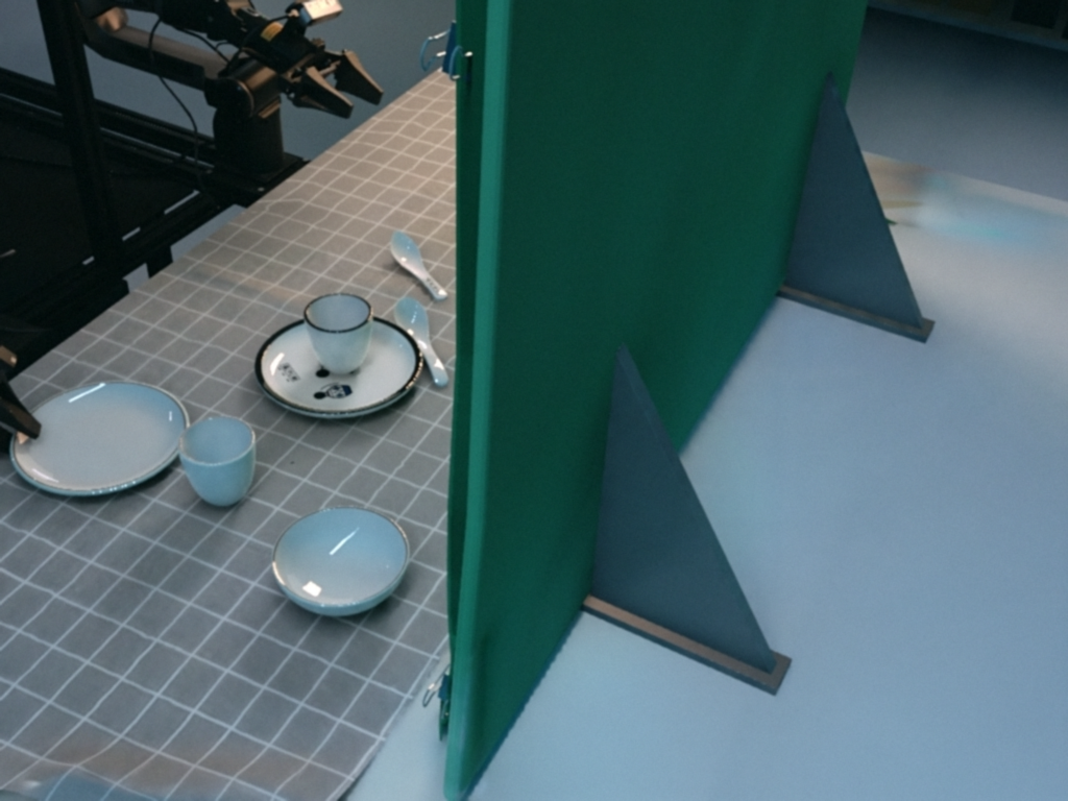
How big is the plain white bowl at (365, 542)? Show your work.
Physical span ≈ 12.6 cm
Endpoints: (271, 560), (408, 560)
Apparent span = 408 - 271 = 137 px
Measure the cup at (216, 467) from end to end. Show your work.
Physical span ≈ 8.8 cm
Endpoints: (216, 416), (216, 504)
Apparent span = 504 - 416 = 88 px
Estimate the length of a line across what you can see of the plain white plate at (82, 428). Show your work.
Physical span ≈ 18.0 cm
Endpoints: (11, 460), (188, 416)
Apparent span = √((188 - 11)² + (460 - 416)²) = 182 px
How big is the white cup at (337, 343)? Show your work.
Physical span ≈ 9.1 cm
Endpoints: (337, 293), (337, 373)
Apparent span = 373 - 293 = 80 px
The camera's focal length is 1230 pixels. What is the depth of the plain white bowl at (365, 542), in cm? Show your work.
Depth = focal length × physical span / apparent span = 1230 × 12.6 / 137 = 113.1 cm
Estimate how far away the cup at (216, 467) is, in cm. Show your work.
Depth = focal length × physical span / apparent span = 1230 × 8.8 / 88 = 123.0 cm
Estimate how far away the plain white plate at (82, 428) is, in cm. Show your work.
Depth = focal length × physical span / apparent span = 1230 × 18.0 / 182 = 121.6 cm
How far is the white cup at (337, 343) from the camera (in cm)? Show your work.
Depth = focal length × physical span / apparent span = 1230 × 9.1 / 80 = 139.9 cm
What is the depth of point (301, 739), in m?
1.03
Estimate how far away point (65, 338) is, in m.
1.84
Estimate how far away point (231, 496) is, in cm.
121.9
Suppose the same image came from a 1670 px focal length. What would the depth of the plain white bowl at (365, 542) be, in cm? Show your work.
Depth = focal length × physical span / apparent span = 1670 × 12.6 / 137 = 153.6 cm
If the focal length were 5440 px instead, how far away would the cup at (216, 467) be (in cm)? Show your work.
Depth = focal length × physical span / apparent span = 5440 × 8.8 / 88 = 544.0 cm
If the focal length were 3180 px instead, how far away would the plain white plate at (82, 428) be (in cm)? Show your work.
Depth = focal length × physical span / apparent span = 3180 × 18.0 / 182 = 314.5 cm
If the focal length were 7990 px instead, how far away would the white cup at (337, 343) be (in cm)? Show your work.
Depth = focal length × physical span / apparent span = 7990 × 9.1 / 80 = 908.9 cm
